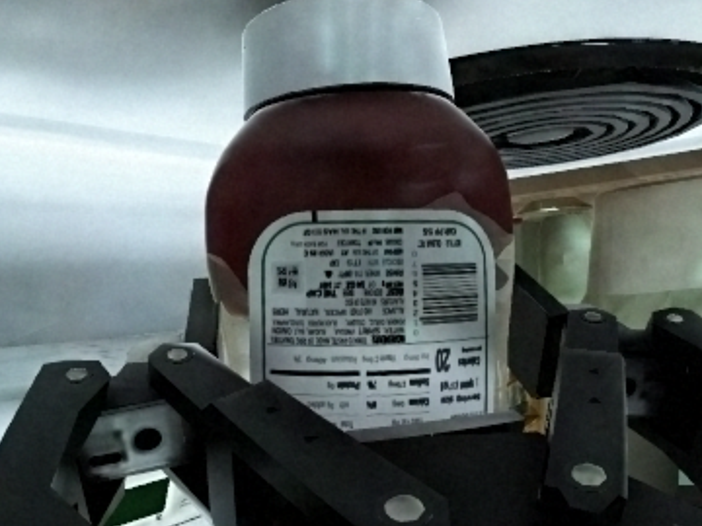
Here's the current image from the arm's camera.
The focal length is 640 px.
Q1. Check whether the distance from the camera to the point at column 467, row 65 exceeds 0.3 m.
A1. no

Q2. Checking: how far is the point at column 431, row 193 from the point at column 689, row 466?
A2. About 0.081 m, straight-line.

Q3. is the camera less than 0.077 m away from the point at column 426, row 316
A3. no

Q4. Let me know the depth of the point at column 689, row 466.
A4. Its depth is about 0.116 m.

Q5. What depth would a depth sensor at the camera report for the point at column 114, row 314?
A5. It's 0.327 m away.

Q6. Report the point-to-point distance between the point at column 566, row 172 and the point at column 426, row 316.
A6. 0.600 m

